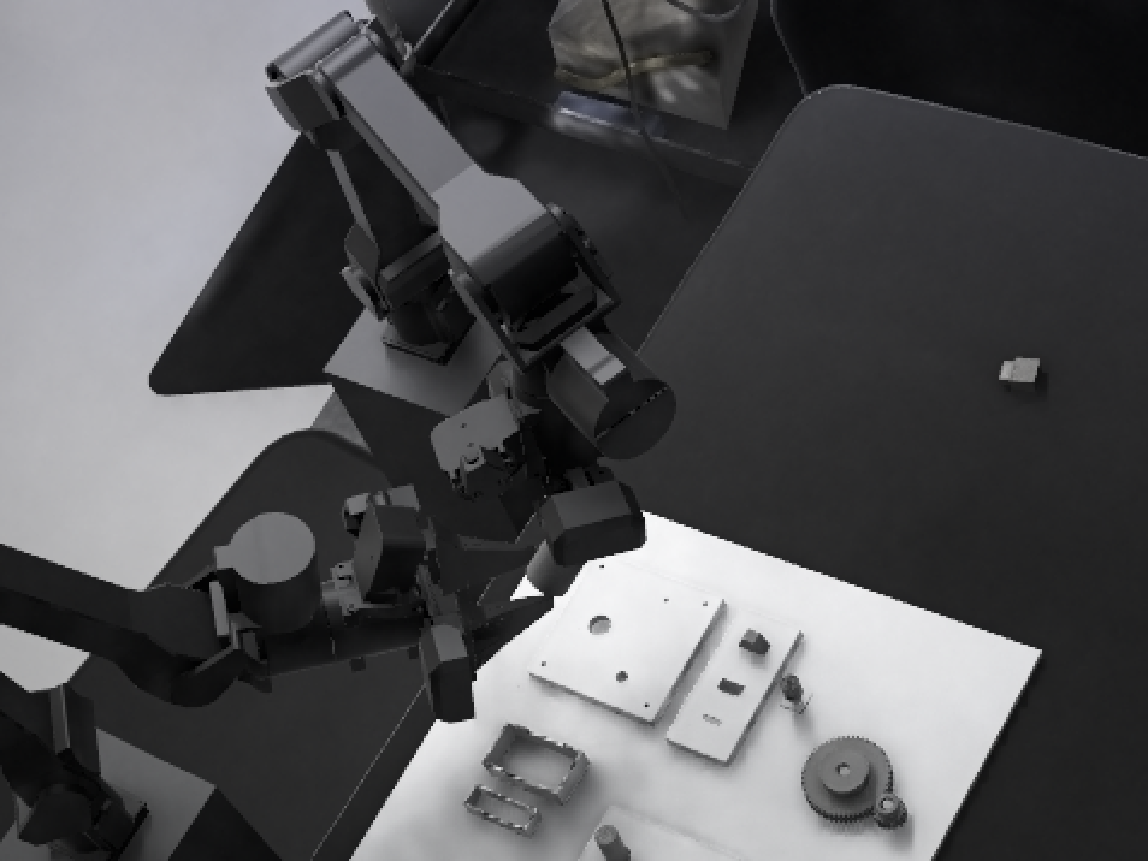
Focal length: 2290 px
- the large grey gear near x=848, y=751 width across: 0.06 meters
